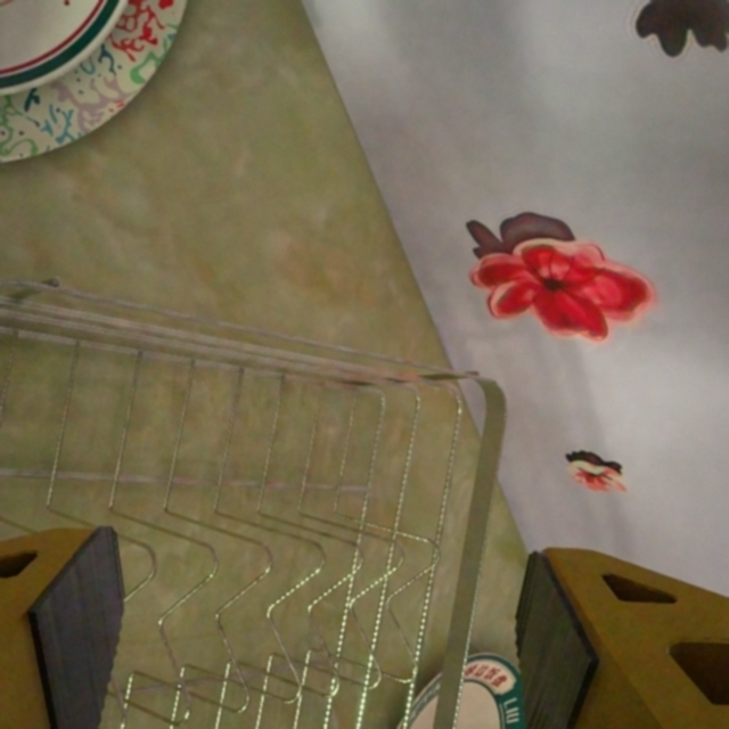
the wire dish rack at [459, 614] depth (from camera) = 0.480 meters.
depth at the spot at [410, 450] = 0.512 meters.
far object the spot at [515, 270] vs the spot at [142, 101] = The spot at [515, 270].
camera proximity the spot at [44, 608] vs the spot at [303, 130] = The spot at [44, 608].
nearer the camera, the spot at [60, 551] or the spot at [353, 524] = The spot at [60, 551].
the wire dish rack at [459, 614] / the spot at [515, 270] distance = 0.204 meters.
